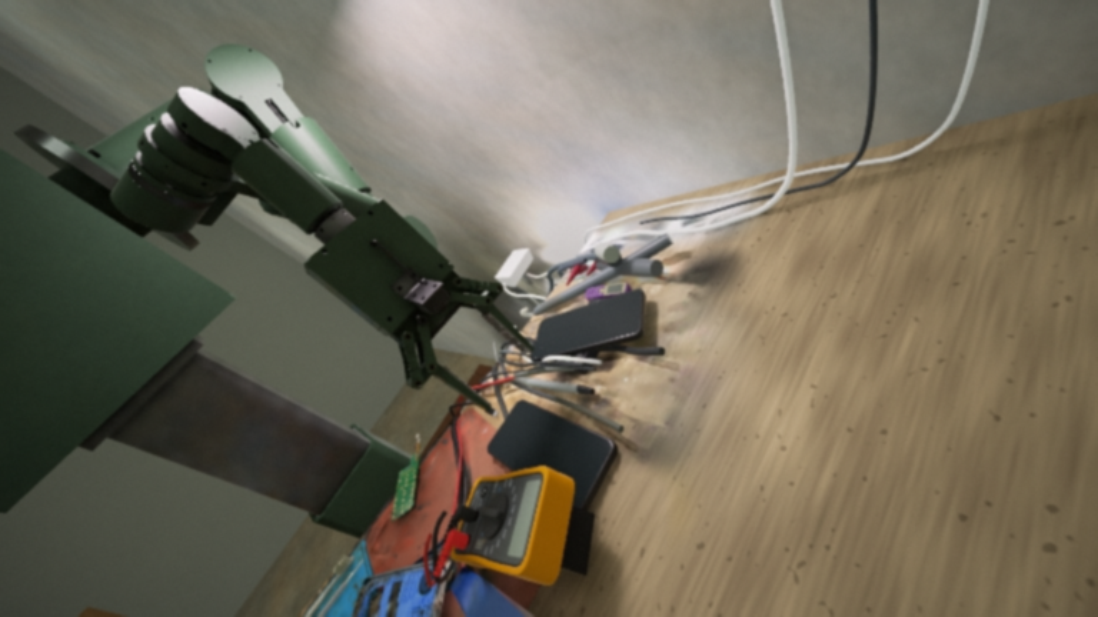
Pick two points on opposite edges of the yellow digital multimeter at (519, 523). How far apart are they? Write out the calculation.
True size ≈ 13.4 cm
Edges: (450, 518), (593, 529)
Size in the image = √((593 - 450)² + (529 - 518)²) = 143 px
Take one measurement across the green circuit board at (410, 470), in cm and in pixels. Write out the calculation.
True size ≈ 11.9 cm
Edges: (402, 517), (418, 434)
Size in the image = √((418 - 402)² + (517 - 434)²) = 85 px
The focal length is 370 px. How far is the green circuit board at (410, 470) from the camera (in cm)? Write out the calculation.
Depth = focal length × true size / size in the image = 370 × 11.9 / 85 = 51.8 cm
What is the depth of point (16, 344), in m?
0.39
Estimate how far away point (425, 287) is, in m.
0.35
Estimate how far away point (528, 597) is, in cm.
31.8
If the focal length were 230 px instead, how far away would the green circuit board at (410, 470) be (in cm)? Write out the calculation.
Depth = focal length × true size / size in the image = 230 × 11.9 / 85 = 32.2 cm
